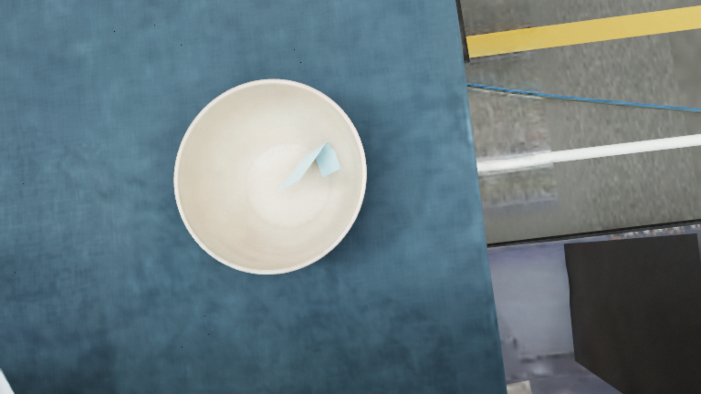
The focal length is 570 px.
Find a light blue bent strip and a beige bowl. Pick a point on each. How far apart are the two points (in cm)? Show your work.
Light blue bent strip: pixel (327, 160), depth ≈ 38.1 cm
Beige bowl: pixel (295, 118), depth ≈ 37.7 cm
Gap in the image plane ≈ 3.5 cm
Depth gap = 38.1 - 37.7 = 0.4 cm
Distance = √(gap in the image plane² + depth gap²) = √(3.5² + 0.4²) = 3.5 cm
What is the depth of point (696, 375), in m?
0.372
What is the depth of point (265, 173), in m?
0.389
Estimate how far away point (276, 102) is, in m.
0.365
